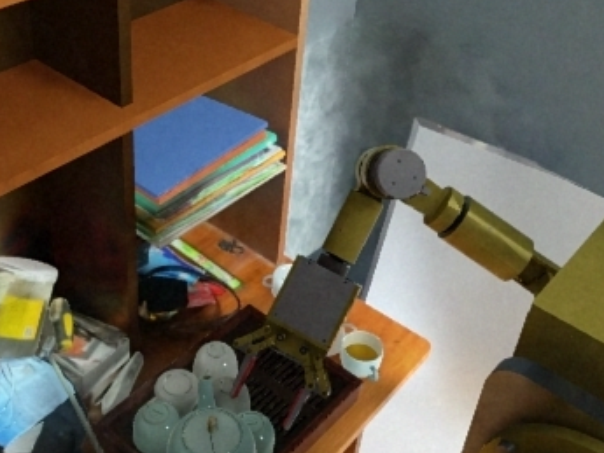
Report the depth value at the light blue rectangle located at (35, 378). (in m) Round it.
1.15
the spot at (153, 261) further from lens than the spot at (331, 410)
yes
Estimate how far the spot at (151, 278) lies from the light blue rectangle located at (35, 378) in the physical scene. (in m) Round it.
0.26
